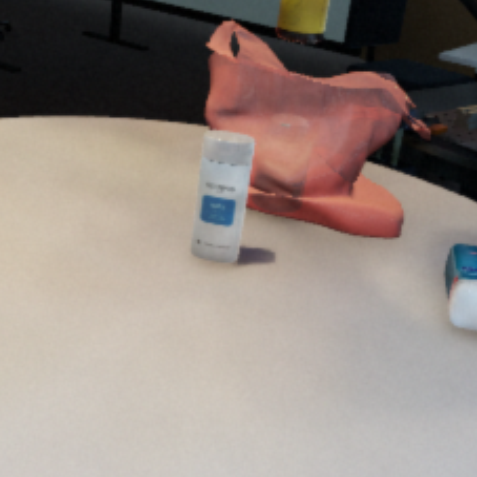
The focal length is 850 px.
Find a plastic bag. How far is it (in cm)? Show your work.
Position in the image: (333, 192)
Endpoints: (279, 216), (322, 77)
Span in pixels = sqrt((322 - 279)^2 + (216 - 77)^2) = 145 px
Physical span: about 14.8 cm
Distance = focal length * physical span / span in pixels = 850 * 14.8 / 145 = 86.8 cm
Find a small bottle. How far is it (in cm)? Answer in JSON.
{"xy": [219, 181], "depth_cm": 74.9}
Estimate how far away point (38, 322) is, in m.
0.660
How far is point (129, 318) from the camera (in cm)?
67.8
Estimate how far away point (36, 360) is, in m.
0.614
